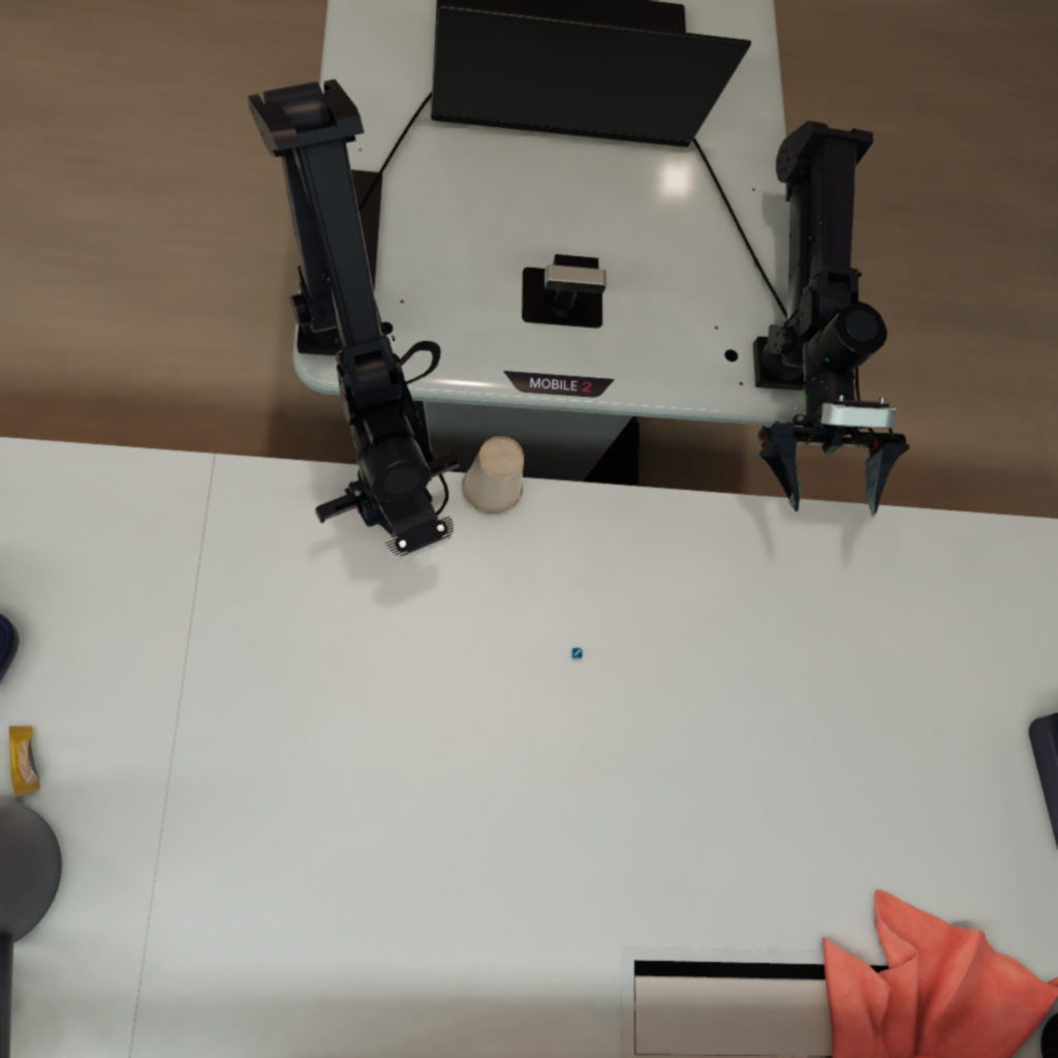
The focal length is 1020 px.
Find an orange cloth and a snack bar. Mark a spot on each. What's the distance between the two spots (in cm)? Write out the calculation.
Orange cloth: at (950, 984), depth ~ 112.7 cm
Snack bar: at (20, 765), depth ~ 108.1 cm
Gap in the image plane ~ 103.3 cm
Depth gap = 112.7 - 108.1 = 4.6 cm
Total distance = sqrt(gap in the image plane**2 + depth gap**2) = sqrt(103.3**2 + 4.6**2) = 103.4 cm
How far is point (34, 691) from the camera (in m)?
1.124
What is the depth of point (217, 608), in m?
1.183
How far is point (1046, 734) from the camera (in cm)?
123.5
